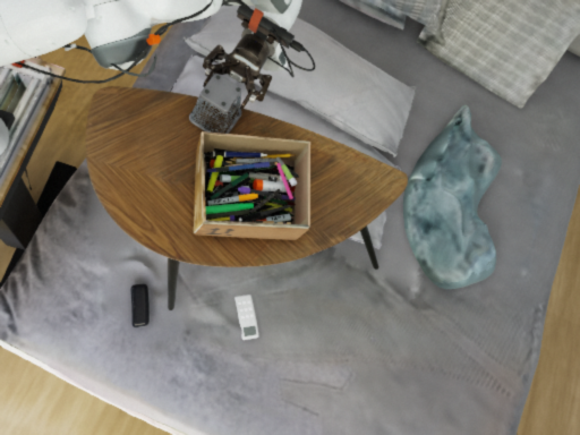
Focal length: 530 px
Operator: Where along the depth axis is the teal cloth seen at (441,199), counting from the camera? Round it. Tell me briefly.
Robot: Estimated at 1.8 meters.
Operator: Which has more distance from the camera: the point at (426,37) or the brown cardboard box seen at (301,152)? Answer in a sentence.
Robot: I think the point at (426,37).
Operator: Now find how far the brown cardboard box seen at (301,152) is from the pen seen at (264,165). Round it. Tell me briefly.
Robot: ~0.1 meters
